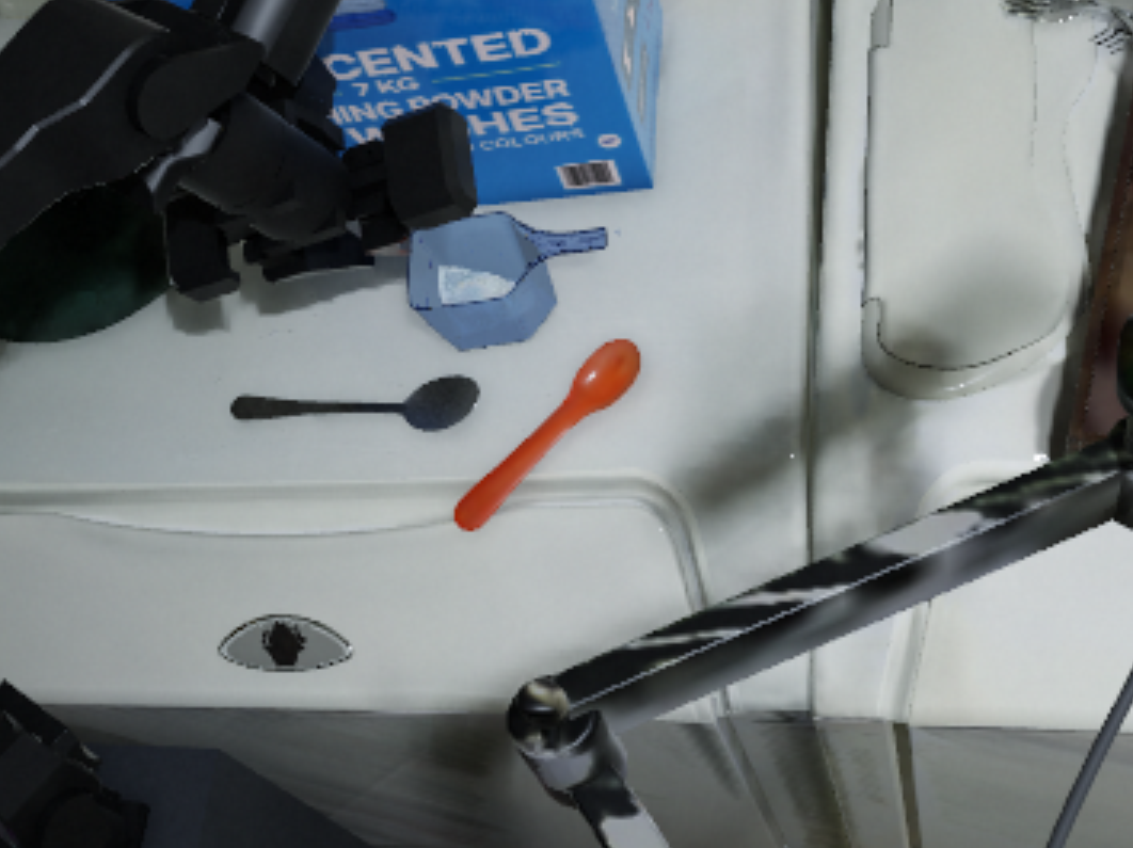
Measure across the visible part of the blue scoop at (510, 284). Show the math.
Physical span ~ 8.5 cm
Edges: (498, 211), (520, 341)
Span in the image = sqrt((520 - 498)**2 + (341 - 211)**2) = 132 px
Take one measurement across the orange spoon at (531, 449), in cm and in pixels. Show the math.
Physical span ~ 16.1 cm
Edges: (457, 524), (636, 346)
Span in the image = sqrt((636 - 457)**2 + (524 - 346)**2) = 252 px
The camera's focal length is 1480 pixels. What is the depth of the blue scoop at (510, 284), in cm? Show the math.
Depth = focal length * physical span / span in the image = 1480 * 8.5 / 132 = 95.3 cm
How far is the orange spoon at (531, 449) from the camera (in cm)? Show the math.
Depth = focal length * physical span / span in the image = 1480 * 16.1 / 252 = 94.6 cm
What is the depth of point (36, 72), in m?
0.638
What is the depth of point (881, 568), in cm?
47.4
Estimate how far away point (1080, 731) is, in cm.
87.2
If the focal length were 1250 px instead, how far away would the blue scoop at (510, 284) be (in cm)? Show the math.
Depth = focal length * physical span / span in the image = 1250 * 8.5 / 132 = 80.5 cm
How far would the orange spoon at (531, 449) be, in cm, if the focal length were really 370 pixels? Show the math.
Depth = focal length * physical span / span in the image = 370 * 16.1 / 252 = 23.6 cm
